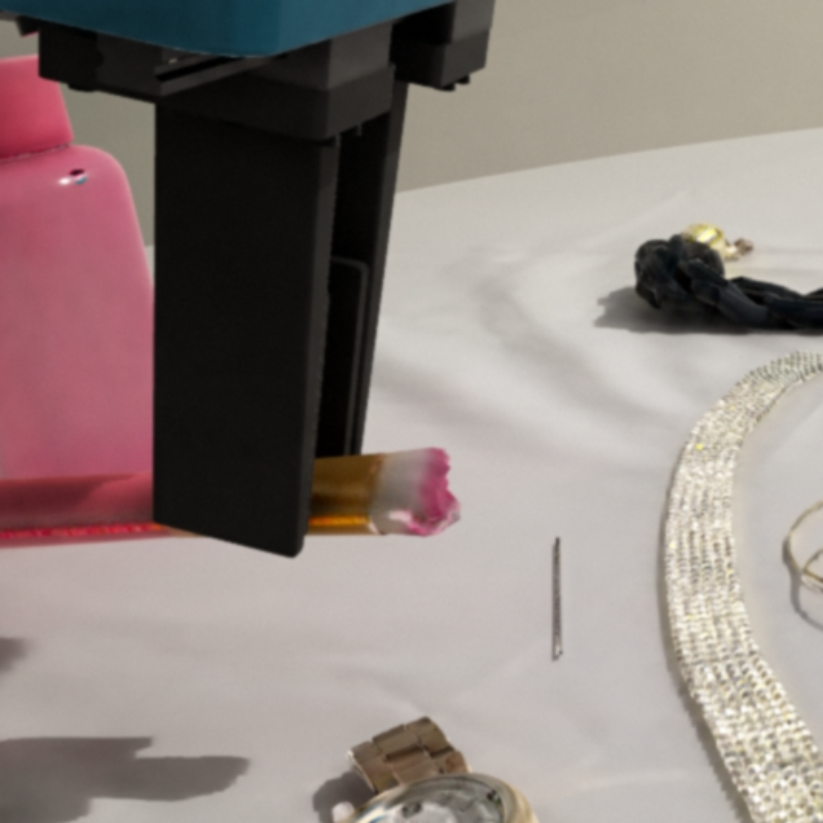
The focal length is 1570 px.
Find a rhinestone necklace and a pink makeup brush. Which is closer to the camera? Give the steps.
Rhinestone necklace: pixel (728, 423), depth: about 40.6 cm
Pink makeup brush: pixel (118, 514), depth: about 25.6 cm
Depths: 25.6 < 40.6
Closer to the camera: pink makeup brush
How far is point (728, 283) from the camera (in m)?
0.502
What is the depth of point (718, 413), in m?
0.415
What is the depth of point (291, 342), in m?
0.225
